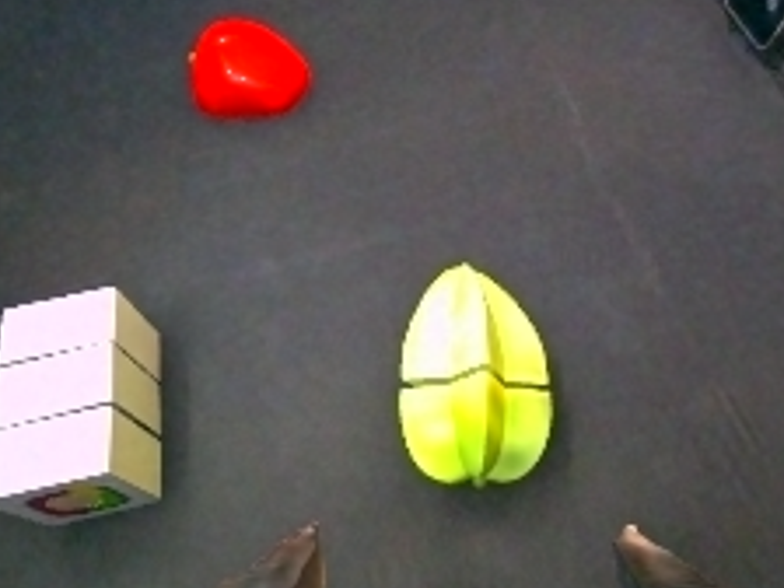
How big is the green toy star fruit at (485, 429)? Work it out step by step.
Physical span ≈ 4.9 cm
Edge pixels: (406, 447), (552, 414)
Span in pixels = √((552 − 406)² + (447 − 414)²) = 150 px
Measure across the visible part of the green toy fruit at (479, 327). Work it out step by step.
Physical span ≈ 4.3 cm
Edge pixels: (409, 327), (532, 327)
Span in pixels = 532 − 409 = 123 px
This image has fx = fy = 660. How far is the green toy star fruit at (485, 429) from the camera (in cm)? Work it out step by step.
Distance from the camera = focal length × physical span / span in pixels = 660 × 4.9 / 150 = 21.6 cm
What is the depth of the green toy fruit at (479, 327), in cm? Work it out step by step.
Distance from the camera = focal length × physical span / span in pixels = 660 × 4.3 / 123 = 23.1 cm
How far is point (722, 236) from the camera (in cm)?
27.8
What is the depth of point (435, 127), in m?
0.313
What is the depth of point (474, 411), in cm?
20.1
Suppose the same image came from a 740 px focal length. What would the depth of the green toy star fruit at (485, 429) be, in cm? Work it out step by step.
Distance from the camera = focal length × physical span / span in pixels = 740 × 4.9 / 150 = 24.2 cm
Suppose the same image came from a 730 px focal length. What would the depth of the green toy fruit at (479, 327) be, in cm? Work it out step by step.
Distance from the camera = focal length × physical span / span in pixels = 730 × 4.3 / 123 = 25.5 cm
